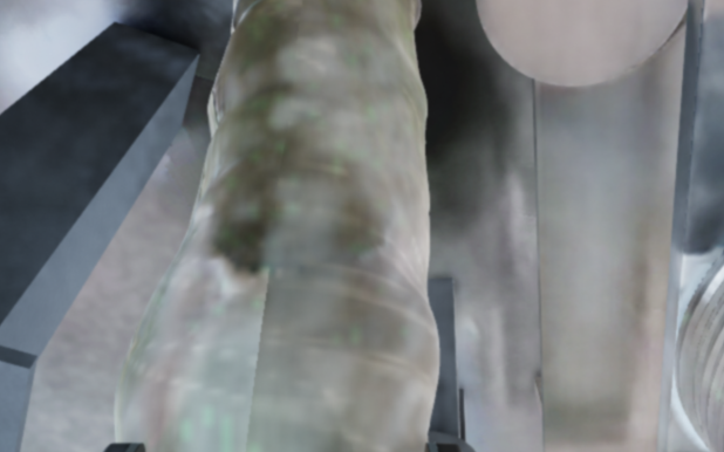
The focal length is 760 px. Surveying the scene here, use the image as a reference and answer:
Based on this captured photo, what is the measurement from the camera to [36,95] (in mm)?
838

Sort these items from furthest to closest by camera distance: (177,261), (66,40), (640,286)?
(66,40), (640,286), (177,261)

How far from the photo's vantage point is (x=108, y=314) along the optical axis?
4.549 feet

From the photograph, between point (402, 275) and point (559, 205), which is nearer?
point (402, 275)

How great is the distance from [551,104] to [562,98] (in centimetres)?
1.5

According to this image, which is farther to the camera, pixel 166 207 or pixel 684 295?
pixel 166 207

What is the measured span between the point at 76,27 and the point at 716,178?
39.46 inches

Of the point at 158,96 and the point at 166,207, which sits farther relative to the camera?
the point at 166,207

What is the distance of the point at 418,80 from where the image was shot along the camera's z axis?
0.847 ft

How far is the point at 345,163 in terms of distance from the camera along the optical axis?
0.680ft

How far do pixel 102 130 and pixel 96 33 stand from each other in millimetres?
381

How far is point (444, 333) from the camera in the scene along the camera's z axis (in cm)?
120.4

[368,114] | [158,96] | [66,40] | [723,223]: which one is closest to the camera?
[368,114]

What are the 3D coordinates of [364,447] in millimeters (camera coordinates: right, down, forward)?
(1, 50, 171)

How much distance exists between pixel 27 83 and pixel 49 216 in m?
0.610

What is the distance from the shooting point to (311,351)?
0.175 metres

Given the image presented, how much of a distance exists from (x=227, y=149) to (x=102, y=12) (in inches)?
39.82

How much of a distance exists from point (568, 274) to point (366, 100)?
0.881 metres

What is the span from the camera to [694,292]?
413mm

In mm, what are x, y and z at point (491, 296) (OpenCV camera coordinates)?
(232, 127, 1350)

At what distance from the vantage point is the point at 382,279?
19.5cm

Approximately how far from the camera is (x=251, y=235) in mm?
190

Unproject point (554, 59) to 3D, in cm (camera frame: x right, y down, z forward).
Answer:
(21.4, -18.5, 83.8)
